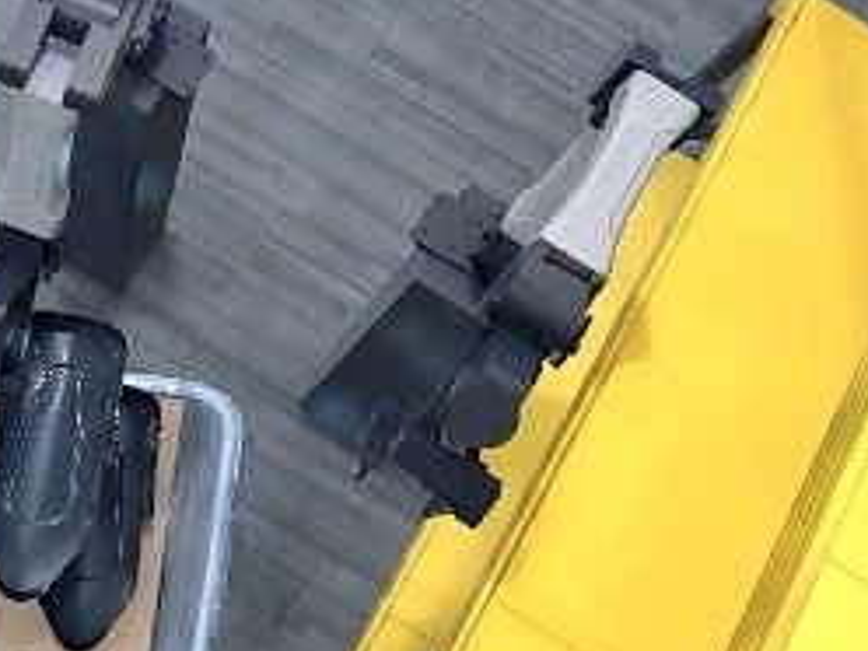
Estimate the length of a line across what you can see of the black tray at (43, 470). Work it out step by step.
Actual size ≈ 32.7 cm
Opposite edges: (24, 601), (67, 312)
Size in pixels = sqrt((67 - 24)^2 + (601 - 312)^2) = 292 px
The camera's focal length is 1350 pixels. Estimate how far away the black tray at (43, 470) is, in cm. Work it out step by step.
Distance = focal length * actual size / size in pixels = 1350 * 32.7 / 292 = 151.2 cm
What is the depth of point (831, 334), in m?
1.687
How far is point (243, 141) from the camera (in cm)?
245.8
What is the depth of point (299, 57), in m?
2.521
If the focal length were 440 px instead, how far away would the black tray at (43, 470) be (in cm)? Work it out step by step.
Distance = focal length * actual size / size in pixels = 440 * 32.7 / 292 = 49.3 cm
